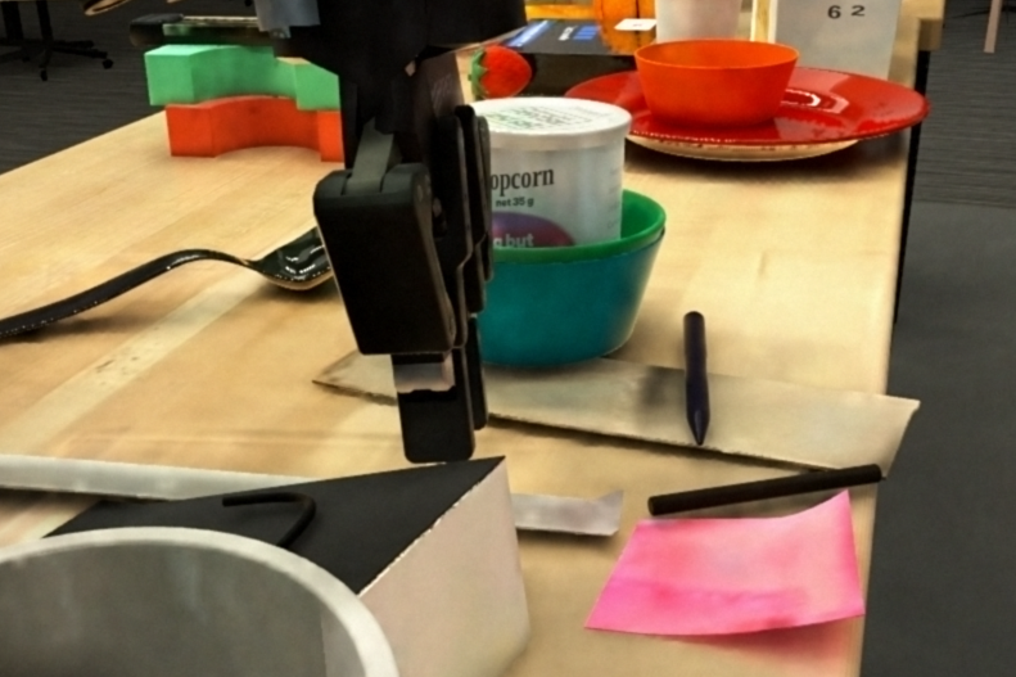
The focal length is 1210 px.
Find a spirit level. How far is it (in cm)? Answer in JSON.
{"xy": [217, 30], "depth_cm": 87.5}
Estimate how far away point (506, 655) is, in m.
0.34
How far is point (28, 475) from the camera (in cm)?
42.7
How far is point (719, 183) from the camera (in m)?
0.77
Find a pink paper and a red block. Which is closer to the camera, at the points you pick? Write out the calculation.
Pink paper: at (654, 571), depth ≈ 37.7 cm
Red block: at (198, 122), depth ≈ 86.3 cm
Comparison: 37.7 < 86.3
Closer: pink paper
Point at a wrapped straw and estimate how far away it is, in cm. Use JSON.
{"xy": [57, 479], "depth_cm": 42.5}
